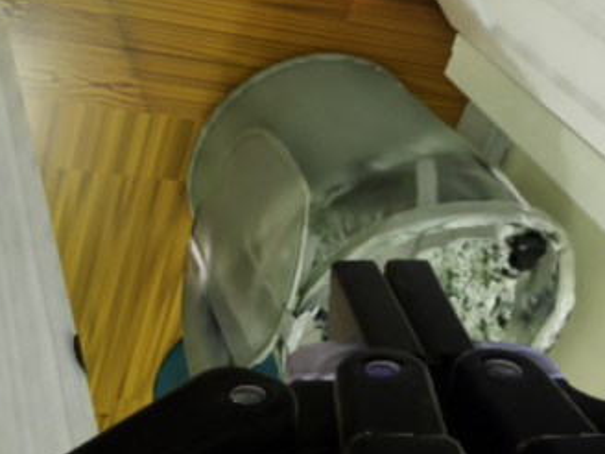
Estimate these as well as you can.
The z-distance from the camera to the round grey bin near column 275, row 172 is 1.4 metres.
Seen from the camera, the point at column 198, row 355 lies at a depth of 1.5 metres.
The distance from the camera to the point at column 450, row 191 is 1.3 metres.
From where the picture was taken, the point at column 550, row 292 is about 1.5 metres away.
